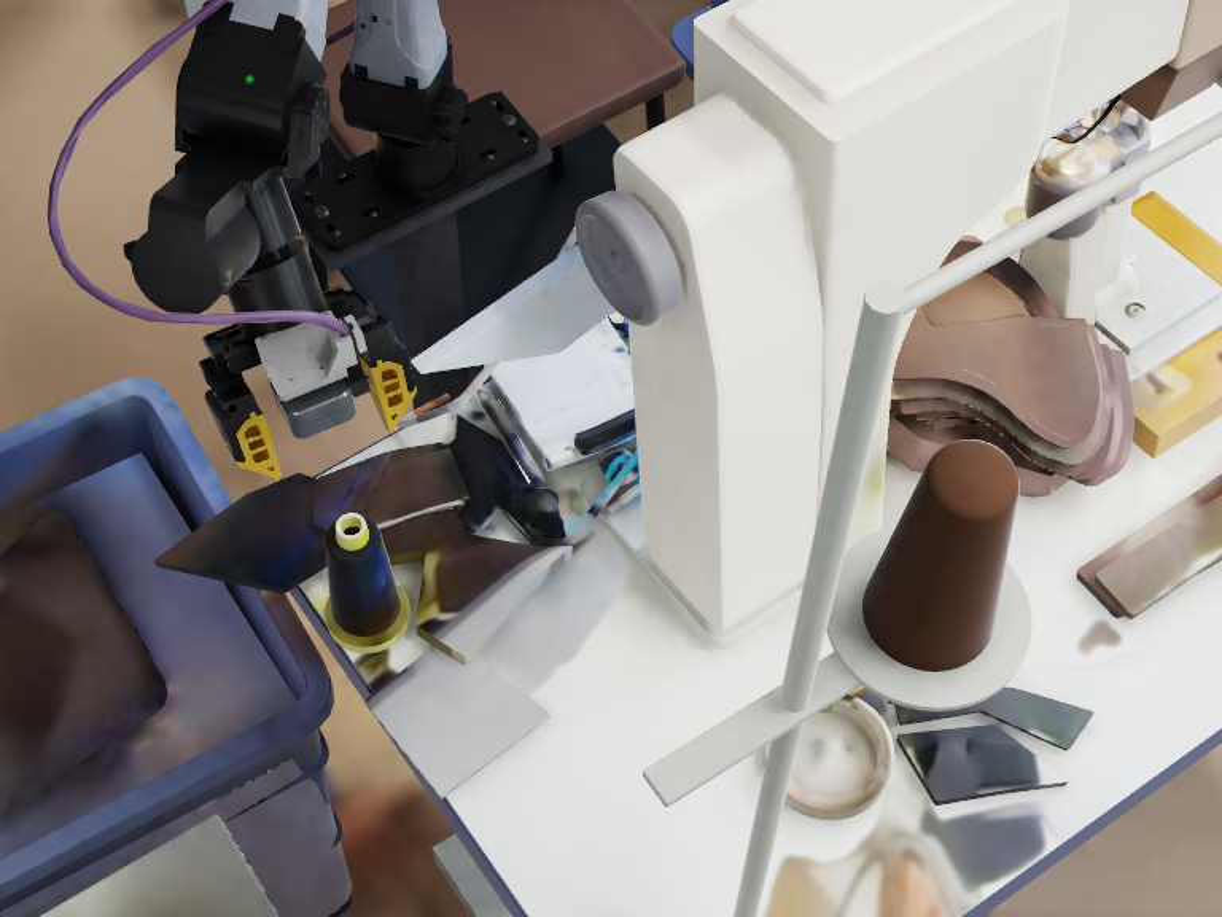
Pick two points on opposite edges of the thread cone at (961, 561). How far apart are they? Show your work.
Actual span ≈ 5.4 cm
Opposite edges: (895, 528), (1002, 582)
Span in the image = √((1002 − 895)² + (582 − 528)²) = 120 px
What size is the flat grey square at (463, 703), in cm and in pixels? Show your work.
Actual span ≈ 8.7 cm
Opposite edges: (404, 751), (501, 674)
Span in the image = √((501 − 404)² + (751 − 674)²) = 124 px
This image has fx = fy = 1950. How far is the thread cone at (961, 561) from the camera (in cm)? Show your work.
Depth = focal length × actual span ÷ span in the image = 1950 × 5.4 ÷ 120 = 87.8 cm
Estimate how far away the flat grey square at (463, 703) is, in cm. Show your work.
Depth = focal length × actual span ÷ span in the image = 1950 × 8.7 ÷ 124 = 136.8 cm
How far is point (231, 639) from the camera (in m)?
1.660
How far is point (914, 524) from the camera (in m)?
0.853
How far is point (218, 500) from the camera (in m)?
1.628
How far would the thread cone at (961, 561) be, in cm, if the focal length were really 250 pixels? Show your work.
Depth = focal length × actual span ÷ span in the image = 250 × 5.4 ÷ 120 = 11.2 cm
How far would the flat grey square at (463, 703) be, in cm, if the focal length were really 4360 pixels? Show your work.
Depth = focal length × actual span ÷ span in the image = 4360 × 8.7 ÷ 124 = 305.9 cm
